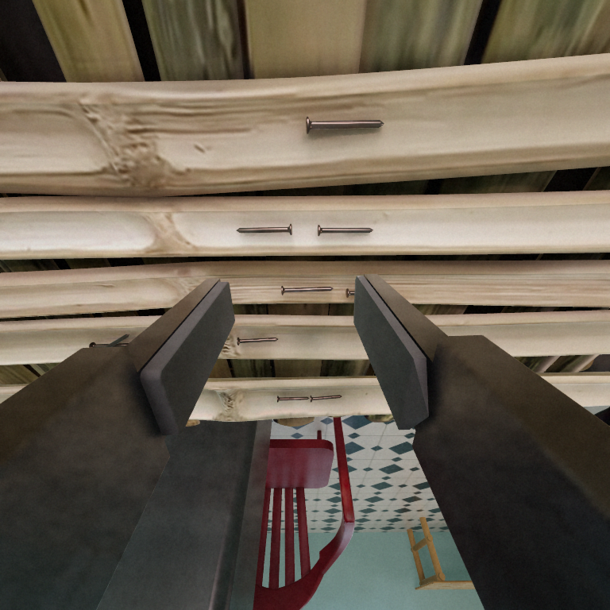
Input: If the jaws kept going straight ahead, would they pass within 2 centimetres of point (x=355, y=212)? Write 1 for yes and 0 for no.
Output: 0
Input: How much should the hand move in the plane perpendicular to the gripper's axis to point right at point (x=557, y=336), in centimeters?
Output: 14.1 centimetres right and 4.0 centimetres down should do it.
Input: Say whether the arm needs to shift left or right to align with point (x=193, y=522).
Output: Left.
Input: How far is point (x=355, y=212) beyond where the jaws currently end, along the gripper axis, in centimeters?
Output: 2.5 centimetres or so.
Input: Distance from the jaw tips to point (x=193, y=522) along the approach axis, in centimeters?
Output: Something like 8.6 centimetres.
